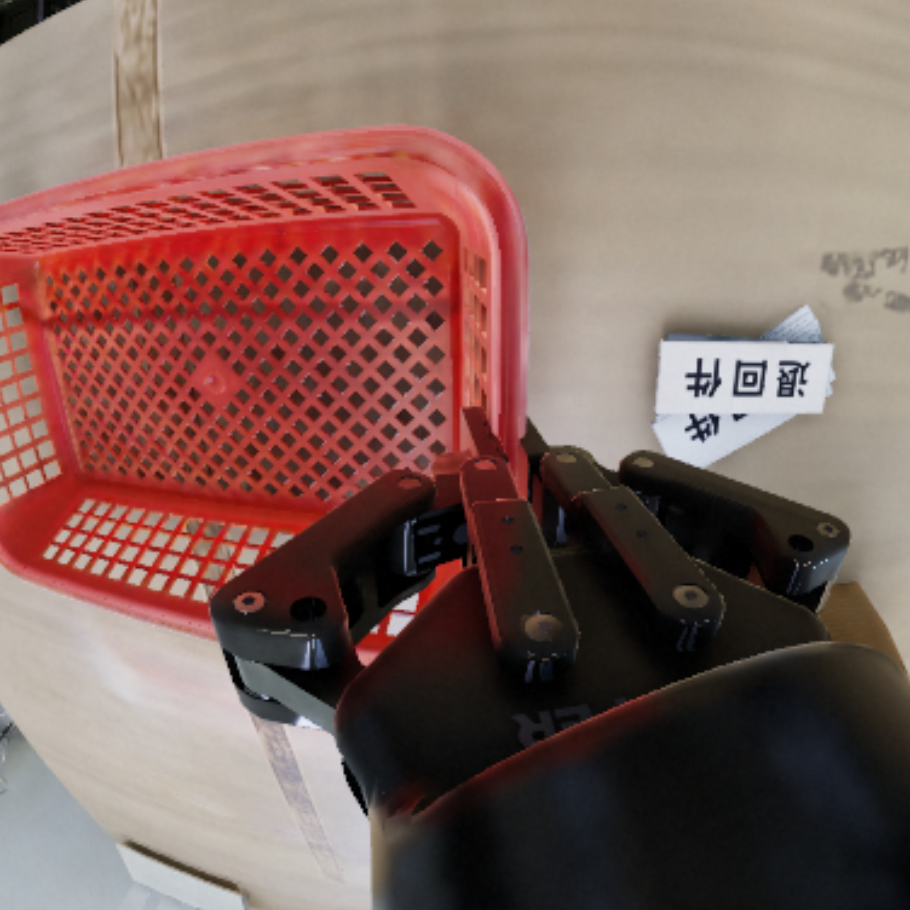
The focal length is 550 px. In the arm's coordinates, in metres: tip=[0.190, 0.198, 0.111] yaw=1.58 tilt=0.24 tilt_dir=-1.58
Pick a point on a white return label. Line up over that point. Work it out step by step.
White return label: pixel (741, 381)
Where the gripper would land: (497, 380)
Offset right in the picture ~ 0.102 m
Offset up in the picture ~ 0.006 m
Picture right, in the arm's axes = (cos(yaw), sin(yaw)) = (cos(1.58), sin(1.58)) = (-0.009, 1.000)
Picture up, in the arm's axes = (-sin(yaw), cos(yaw)) = (-1.000, -0.009)
Move = offset right * picture right + offset up * picture up = 0.102 * (-0.009, 1.000) + 0.006 * (-1.000, -0.009) = (-0.007, 0.102) m
Target = tip + move = (0.190, 0.198) + (-0.007, 0.102) = (0.183, 0.300) m
Distance to move = sqrt((-0.007)**2 + 0.102**2) = 0.102 m
Already lined up (within 0.02 m)? 0.102 >= 0.02, so no
